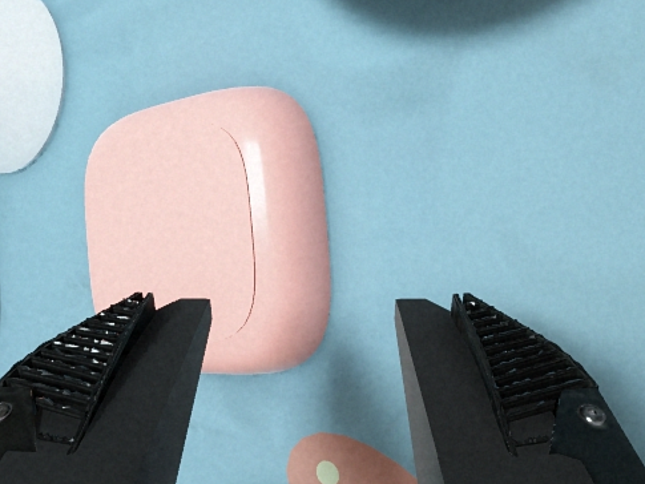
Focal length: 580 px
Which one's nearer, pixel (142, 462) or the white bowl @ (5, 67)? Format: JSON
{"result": "pixel (142, 462)"}
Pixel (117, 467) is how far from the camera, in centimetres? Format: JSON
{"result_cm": 10.6}
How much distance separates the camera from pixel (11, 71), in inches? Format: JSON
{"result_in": 12.1}
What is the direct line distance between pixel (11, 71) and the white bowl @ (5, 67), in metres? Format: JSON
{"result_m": 0.003}
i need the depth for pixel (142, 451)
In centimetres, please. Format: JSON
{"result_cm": 11.1}
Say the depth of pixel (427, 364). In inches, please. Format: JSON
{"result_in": 5.4}
